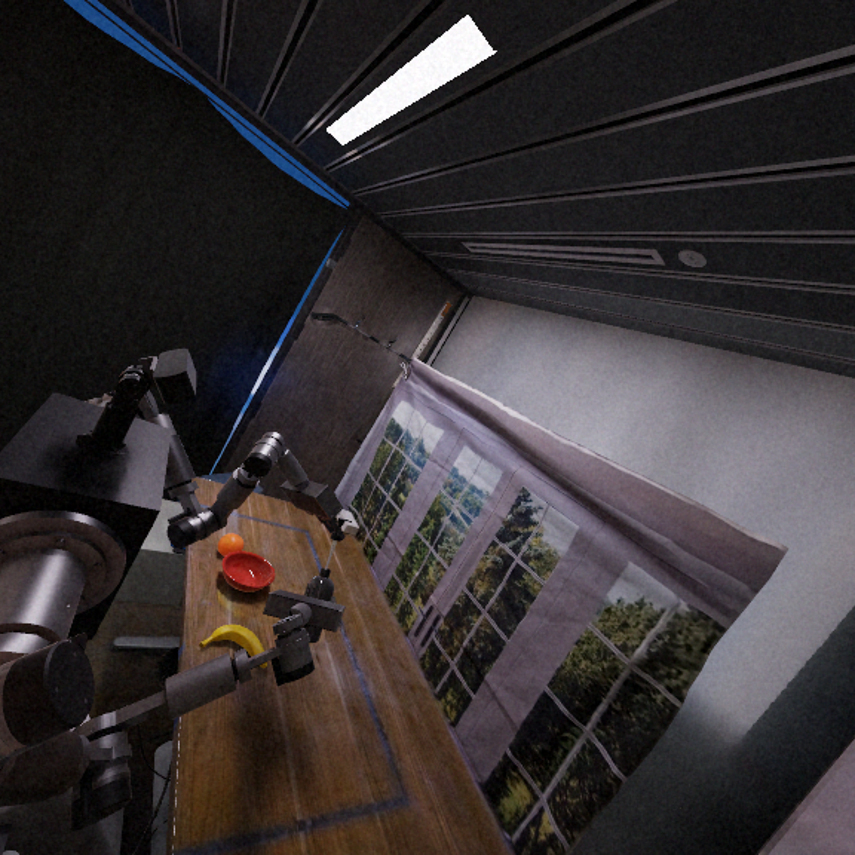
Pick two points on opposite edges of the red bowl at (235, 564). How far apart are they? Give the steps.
Real span ≈ 16.0 cm
Edge pixels: (223, 571), (274, 571)
Apparent span = 274 - 223 = 51 px
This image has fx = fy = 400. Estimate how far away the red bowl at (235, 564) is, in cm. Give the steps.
Depth = focal length * real span / apparent span = 400 * 16.0 / 51 = 125.5 cm
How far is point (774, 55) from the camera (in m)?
0.626
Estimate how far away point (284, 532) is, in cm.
164.3
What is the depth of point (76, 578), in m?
0.469
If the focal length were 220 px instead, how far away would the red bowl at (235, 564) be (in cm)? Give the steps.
Depth = focal length * real span / apparent span = 220 * 16.0 / 51 = 69.0 cm
